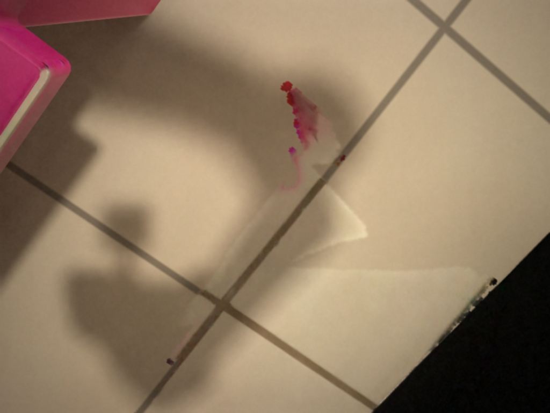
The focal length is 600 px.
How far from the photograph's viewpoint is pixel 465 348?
795 mm

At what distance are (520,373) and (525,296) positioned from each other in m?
0.12

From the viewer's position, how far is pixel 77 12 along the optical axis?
0.49 metres

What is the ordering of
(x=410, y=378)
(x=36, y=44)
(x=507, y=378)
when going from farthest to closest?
(x=410, y=378) > (x=507, y=378) > (x=36, y=44)

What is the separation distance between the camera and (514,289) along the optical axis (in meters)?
0.79

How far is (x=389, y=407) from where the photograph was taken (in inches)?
33.69

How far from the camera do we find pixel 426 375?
831 millimetres

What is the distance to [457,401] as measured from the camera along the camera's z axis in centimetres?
73.9

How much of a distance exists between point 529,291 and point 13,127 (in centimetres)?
66.6

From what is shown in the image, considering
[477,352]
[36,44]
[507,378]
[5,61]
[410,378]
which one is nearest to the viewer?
[5,61]

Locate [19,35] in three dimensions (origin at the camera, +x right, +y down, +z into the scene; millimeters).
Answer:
(-123, -82, 291)

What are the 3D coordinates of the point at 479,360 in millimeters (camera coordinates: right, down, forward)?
(256, 191, 755)

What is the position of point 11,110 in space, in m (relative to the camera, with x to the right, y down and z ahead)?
(-0.123, -0.045, 0.284)

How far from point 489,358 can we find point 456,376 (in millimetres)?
53

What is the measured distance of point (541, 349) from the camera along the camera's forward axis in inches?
26.68

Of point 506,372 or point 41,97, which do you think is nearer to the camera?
point 41,97

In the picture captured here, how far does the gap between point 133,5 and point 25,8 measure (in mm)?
237

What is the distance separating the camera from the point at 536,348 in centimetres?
68.5

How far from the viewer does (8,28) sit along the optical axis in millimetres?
288

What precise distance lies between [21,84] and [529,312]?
65.1cm

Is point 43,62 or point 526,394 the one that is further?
point 526,394

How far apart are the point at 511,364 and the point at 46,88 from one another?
0.61 metres

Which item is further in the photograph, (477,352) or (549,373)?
(477,352)
